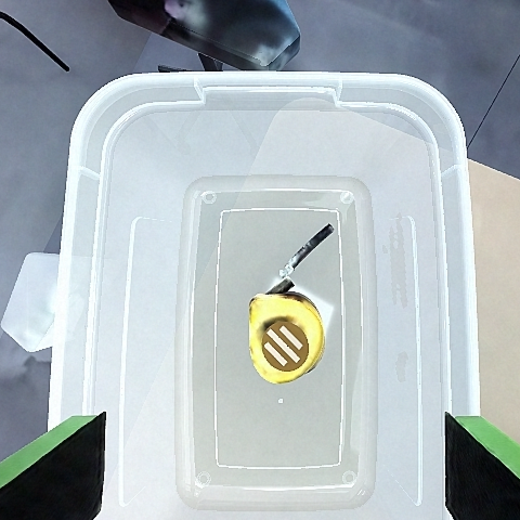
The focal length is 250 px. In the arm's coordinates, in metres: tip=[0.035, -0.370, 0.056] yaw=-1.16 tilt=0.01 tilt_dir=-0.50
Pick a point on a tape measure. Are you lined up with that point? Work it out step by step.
Tape measure: at (276, 360)
Going straight down, the gripper lands at: (287, 333)
Offset right in the image ≈ -0.008 m
Offset up in the image ≈ -0.021 m
Image right, in the arm's axes = (cos(yaw), sin(yaw)) = (cos(-1.16), sin(-1.16)) = (0.399, -0.917)
Image up, in the arm's axes = (-sin(yaw), cos(yaw)) = (0.917, 0.399)
Move = offset right × image right + offset up × image up = -0.008 × (0.399, -0.917) + (-0.021) × (0.917, 0.399) = (-0.022, -0.001) m
New position = tip + move = (0.035, -0.370) + (-0.022, -0.001) = (0.013, -0.371) m
Distance to move = √((-0.022)² + (-0.001)²) = 0.022 m
Lined up (within 0.02 m)? 0.022 ≥ 0.02, so no
